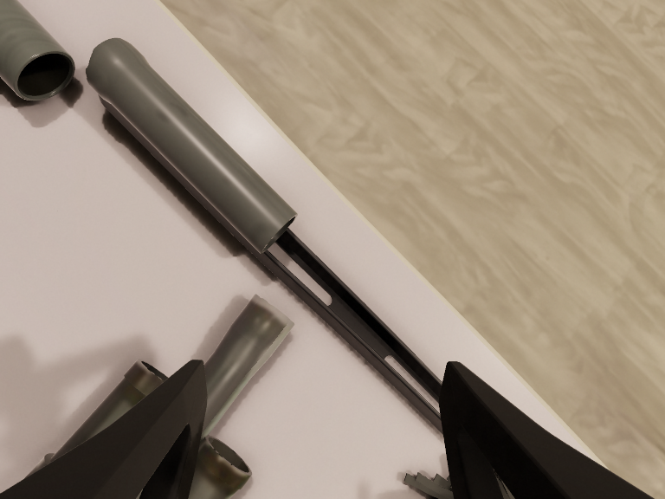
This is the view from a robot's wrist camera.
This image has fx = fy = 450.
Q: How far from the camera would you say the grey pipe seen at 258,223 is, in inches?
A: About 8.2 inches.
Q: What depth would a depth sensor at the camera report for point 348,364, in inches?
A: About 9.4 inches.
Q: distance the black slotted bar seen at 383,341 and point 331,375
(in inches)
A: About 1.3 inches.
